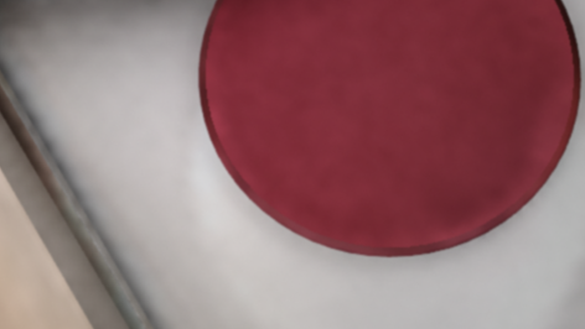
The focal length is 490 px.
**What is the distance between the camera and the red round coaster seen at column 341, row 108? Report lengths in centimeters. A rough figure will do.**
11 centimeters.

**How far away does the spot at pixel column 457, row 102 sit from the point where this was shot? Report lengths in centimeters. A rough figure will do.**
11 centimeters.

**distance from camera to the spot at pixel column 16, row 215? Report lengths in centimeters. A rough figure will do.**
10 centimeters.

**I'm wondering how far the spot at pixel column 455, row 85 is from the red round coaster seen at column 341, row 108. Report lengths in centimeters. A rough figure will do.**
3 centimeters.

